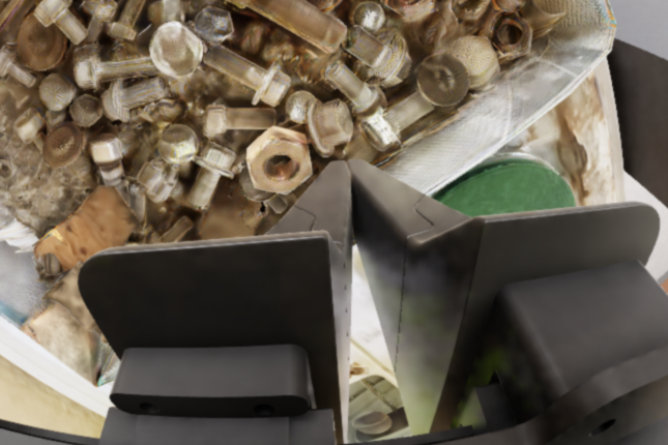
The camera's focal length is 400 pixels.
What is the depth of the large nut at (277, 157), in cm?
13.3
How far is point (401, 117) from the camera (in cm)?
12.7
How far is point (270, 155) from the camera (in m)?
0.118
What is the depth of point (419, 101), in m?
0.124
